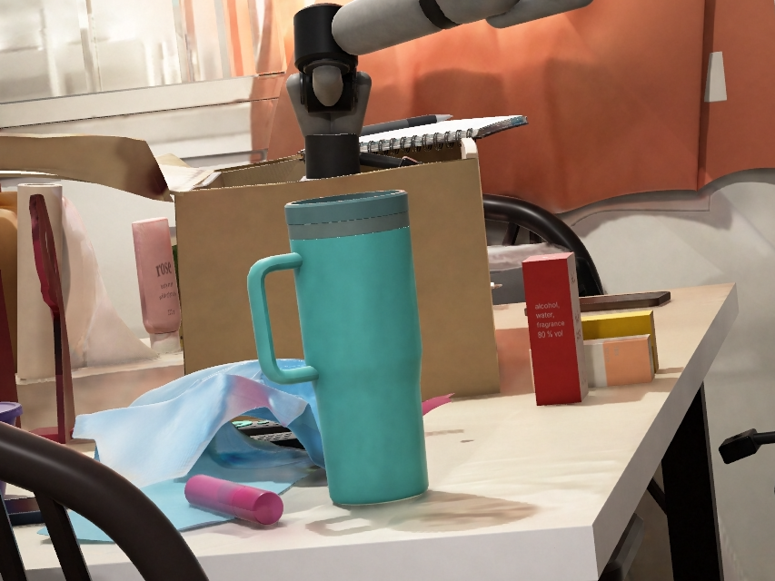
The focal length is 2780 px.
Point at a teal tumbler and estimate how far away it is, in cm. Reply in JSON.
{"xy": [352, 291], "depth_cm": 211.3}
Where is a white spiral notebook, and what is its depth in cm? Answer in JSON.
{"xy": [476, 126], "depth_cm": 305.7}
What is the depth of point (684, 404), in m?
2.72
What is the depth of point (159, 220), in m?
3.46
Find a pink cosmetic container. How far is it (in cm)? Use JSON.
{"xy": [165, 317], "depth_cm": 345.7}
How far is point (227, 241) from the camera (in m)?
2.71
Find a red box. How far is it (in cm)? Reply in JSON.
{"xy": [544, 301], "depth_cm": 258.5}
